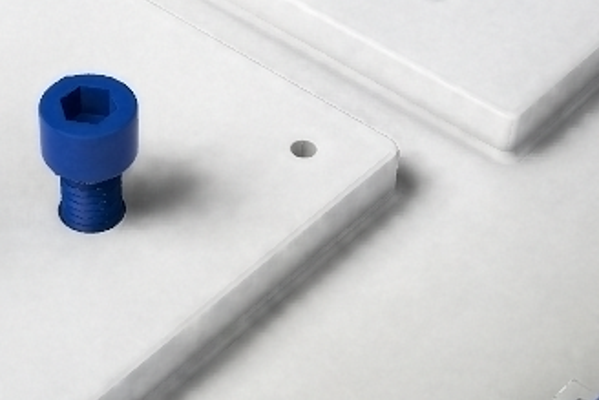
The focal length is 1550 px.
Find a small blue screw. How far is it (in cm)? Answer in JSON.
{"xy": [88, 137], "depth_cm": 19.2}
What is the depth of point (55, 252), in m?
0.202
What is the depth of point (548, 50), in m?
0.237
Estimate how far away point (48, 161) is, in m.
0.198
